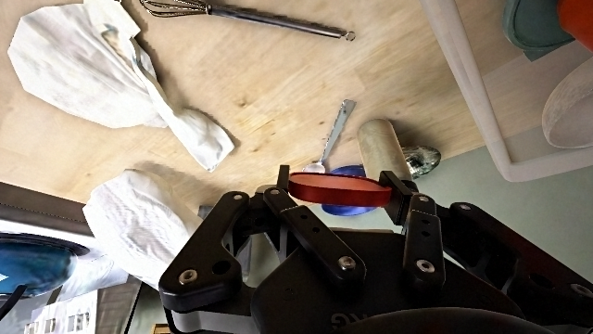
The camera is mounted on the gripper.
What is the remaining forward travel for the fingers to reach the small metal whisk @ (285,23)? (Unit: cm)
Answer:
6.4cm.
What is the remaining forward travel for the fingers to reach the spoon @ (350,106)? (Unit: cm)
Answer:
12.0cm.
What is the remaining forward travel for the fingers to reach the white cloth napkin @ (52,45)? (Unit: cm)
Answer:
6.8cm.
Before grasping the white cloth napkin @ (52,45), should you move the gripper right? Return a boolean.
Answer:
False
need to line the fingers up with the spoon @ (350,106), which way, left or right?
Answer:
Right.
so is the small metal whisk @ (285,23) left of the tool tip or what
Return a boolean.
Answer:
True
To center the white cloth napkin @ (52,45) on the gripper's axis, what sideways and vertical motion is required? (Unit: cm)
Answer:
Left 24.2cm, up 9.3cm.
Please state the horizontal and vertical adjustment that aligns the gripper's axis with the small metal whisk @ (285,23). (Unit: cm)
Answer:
Left 3.7cm, up 10.9cm.
